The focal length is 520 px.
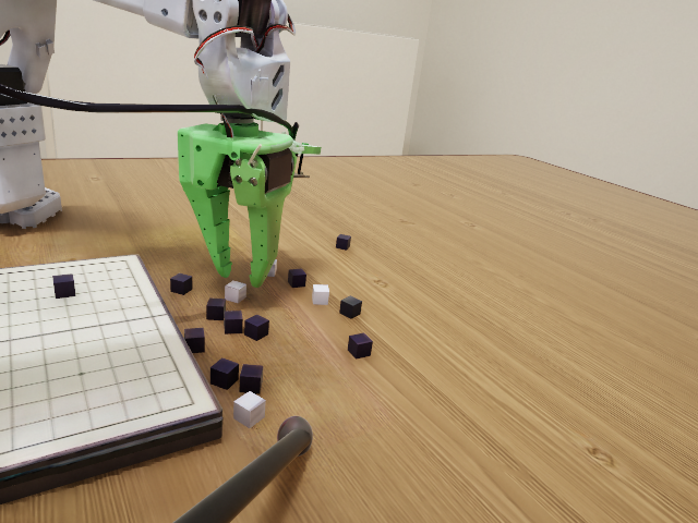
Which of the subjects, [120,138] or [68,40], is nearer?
[68,40]

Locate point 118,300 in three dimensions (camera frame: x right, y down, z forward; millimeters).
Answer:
(-139, 23, 314)

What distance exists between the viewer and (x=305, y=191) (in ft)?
2.07

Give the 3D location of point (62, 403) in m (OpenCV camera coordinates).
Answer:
(-0.125, 0.062, 0.227)

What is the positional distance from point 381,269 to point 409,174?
366 mm

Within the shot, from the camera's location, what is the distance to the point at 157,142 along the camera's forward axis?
1289 millimetres

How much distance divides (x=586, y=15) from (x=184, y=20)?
1598 mm

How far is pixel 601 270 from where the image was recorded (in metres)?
0.49

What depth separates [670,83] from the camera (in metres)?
1.36

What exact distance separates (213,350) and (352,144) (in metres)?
1.35

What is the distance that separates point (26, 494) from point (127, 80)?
46.79 inches

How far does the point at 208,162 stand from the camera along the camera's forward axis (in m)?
0.31

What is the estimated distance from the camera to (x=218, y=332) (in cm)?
32.2

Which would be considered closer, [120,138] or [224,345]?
[224,345]

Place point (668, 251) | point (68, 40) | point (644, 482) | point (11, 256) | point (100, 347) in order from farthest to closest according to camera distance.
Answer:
point (68, 40) > point (668, 251) > point (11, 256) > point (100, 347) > point (644, 482)

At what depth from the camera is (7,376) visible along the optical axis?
239 millimetres

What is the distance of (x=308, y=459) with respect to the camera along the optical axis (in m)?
0.23
